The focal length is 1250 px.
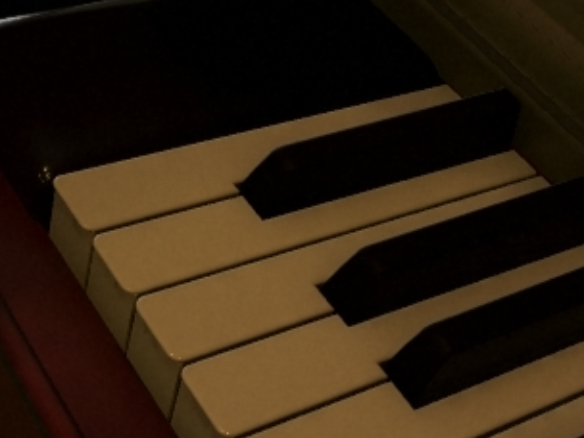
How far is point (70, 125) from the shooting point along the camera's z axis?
354mm

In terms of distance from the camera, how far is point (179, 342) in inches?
11.85

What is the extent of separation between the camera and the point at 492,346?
0.310 metres

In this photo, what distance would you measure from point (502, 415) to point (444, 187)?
8.4 cm

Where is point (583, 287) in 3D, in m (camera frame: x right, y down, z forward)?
(0.075, 0.017, 0.325)

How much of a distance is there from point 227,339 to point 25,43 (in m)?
0.128

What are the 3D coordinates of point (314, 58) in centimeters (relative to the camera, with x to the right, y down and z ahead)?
(0.7, -5.1, 39.9)

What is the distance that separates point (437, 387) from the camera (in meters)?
0.306

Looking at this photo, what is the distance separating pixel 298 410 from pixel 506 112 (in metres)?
0.130

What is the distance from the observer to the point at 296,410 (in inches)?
11.59

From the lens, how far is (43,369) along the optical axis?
1.029ft

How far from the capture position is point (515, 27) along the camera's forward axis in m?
0.384

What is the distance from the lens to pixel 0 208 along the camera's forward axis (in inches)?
13.78

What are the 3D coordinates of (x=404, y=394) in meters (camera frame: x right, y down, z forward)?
(0.027, 0.042, 0.306)

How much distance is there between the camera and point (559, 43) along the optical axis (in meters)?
0.374
